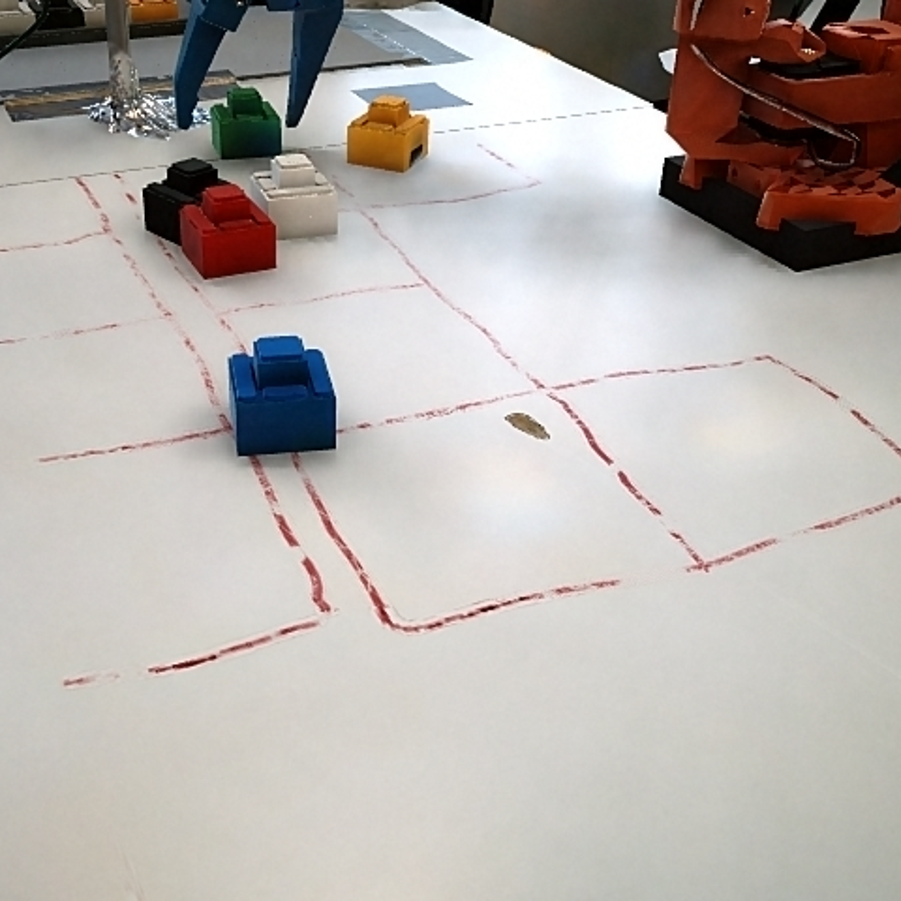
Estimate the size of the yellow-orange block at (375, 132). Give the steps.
True span ≈ 4.3 cm
Opposite edges: (347, 130), (427, 136)
Span in pixels = √((427 − 347)² + (136 − 130)²) = 80 px
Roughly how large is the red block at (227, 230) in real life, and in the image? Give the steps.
True span ≈ 3.7 cm
Opposite edges: (220, 185), (234, 274)
Span in pixels = √((234 − 220)² + (274 − 185)²) = 90 px
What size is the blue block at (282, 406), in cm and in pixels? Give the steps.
True span ≈ 3.7 cm
Opposite edges: (277, 336), (286, 452)
Span in pixels = √((286 − 277)² + (452 − 336)²) = 116 px
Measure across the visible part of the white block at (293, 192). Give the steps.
True span ≈ 3.7 cm
Opposite edges: (289, 154), (298, 238)
Span in pixels = √((298 − 289)² + (238 − 154)²) = 84 px
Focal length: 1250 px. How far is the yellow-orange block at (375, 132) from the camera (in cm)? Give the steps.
Depth = focal length × true span / span in pixels = 1250 × 4.3 / 80 = 67.2 cm
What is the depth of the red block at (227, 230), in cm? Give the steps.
Depth = focal length × true span / span in pixels = 1250 × 3.7 / 90 = 51.4 cm
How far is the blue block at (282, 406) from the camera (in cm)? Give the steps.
Depth = focal length × true span / span in pixels = 1250 × 3.7 / 116 = 39.9 cm
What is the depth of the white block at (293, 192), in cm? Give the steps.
Depth = focal length × true span / span in pixels = 1250 × 3.7 / 84 = 55.1 cm
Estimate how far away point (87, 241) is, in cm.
54.6
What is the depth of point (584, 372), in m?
0.451
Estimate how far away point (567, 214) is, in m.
0.583
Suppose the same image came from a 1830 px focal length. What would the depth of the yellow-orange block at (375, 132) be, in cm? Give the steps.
Depth = focal length × true span / span in pixels = 1830 × 4.3 / 80 = 98.4 cm
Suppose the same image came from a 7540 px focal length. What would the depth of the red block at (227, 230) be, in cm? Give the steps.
Depth = focal length × true span / span in pixels = 7540 × 3.7 / 90 = 310.0 cm
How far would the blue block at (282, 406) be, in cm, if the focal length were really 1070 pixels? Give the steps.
Depth = focal length × true span / span in pixels = 1070 × 3.7 / 116 = 34.1 cm
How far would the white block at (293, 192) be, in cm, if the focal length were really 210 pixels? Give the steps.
Depth = focal length × true span / span in pixels = 210 × 3.7 / 84 = 9.2 cm
